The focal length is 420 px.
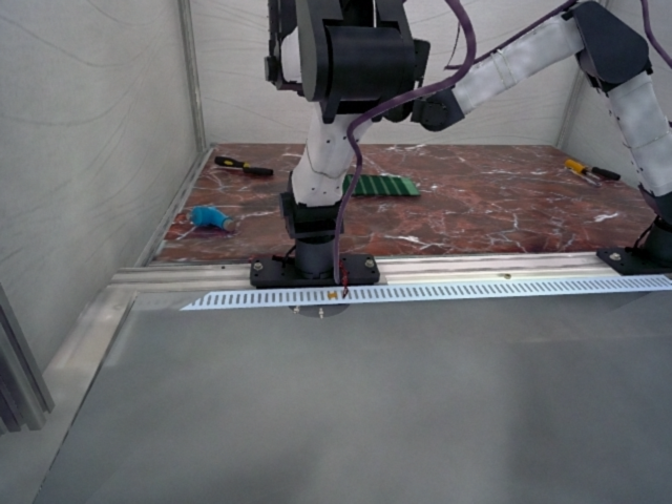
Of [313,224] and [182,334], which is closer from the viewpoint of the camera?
[182,334]

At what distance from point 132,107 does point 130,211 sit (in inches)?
7.62

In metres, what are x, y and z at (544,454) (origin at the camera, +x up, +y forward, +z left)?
(-0.194, 0.400, -0.200)

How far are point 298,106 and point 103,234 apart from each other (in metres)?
0.834

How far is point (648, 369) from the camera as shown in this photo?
0.504 m

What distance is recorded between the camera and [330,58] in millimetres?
355

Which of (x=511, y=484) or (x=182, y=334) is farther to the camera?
(x=182, y=334)

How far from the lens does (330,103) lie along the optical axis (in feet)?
1.244

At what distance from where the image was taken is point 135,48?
783 millimetres

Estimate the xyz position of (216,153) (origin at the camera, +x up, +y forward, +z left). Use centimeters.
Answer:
(28.0, 118.6, 34.0)

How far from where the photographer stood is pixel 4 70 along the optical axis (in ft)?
1.338

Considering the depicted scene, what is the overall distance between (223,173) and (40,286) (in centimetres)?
63.6

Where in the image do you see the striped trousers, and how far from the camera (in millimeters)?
(378, 188), 973 millimeters

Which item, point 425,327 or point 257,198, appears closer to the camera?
point 425,327

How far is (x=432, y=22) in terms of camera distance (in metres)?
1.222

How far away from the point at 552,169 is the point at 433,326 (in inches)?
33.56

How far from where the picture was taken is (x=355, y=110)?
0.409 meters

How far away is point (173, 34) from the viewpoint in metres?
1.067
